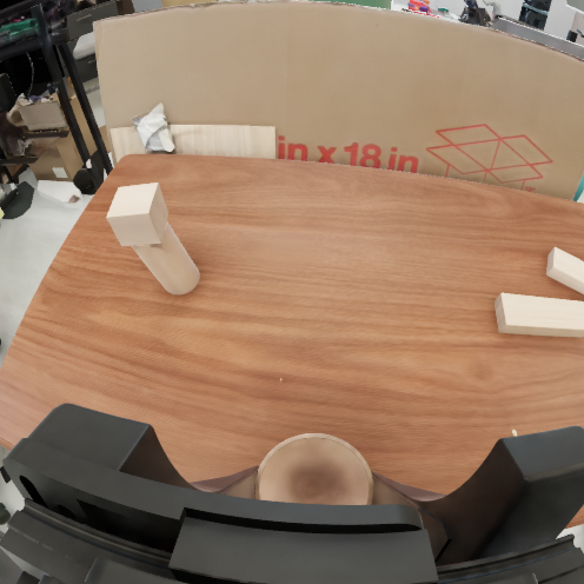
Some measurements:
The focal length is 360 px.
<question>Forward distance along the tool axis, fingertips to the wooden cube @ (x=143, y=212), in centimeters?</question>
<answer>Around 8.7 centimeters.</answer>
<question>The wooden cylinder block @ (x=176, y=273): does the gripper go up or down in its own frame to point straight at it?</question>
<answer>Up.</answer>
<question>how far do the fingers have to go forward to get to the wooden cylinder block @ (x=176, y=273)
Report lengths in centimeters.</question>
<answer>Around 12.5 centimeters.</answer>
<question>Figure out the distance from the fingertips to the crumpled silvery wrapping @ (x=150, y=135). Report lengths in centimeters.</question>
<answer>Around 38.8 centimeters.</answer>
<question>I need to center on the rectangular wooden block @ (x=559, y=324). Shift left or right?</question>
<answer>Right.</answer>
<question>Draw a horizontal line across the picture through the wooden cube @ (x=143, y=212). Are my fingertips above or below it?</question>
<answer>Below.</answer>
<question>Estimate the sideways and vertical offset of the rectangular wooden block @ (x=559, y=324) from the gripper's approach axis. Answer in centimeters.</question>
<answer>Right by 19.5 centimeters, up by 1.3 centimeters.</answer>
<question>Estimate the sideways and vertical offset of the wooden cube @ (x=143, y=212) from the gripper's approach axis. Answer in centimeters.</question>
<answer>Left by 10.3 centimeters, up by 10.4 centimeters.</answer>
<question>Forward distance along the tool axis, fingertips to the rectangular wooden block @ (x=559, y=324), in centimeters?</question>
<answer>Around 11.2 centimeters.</answer>
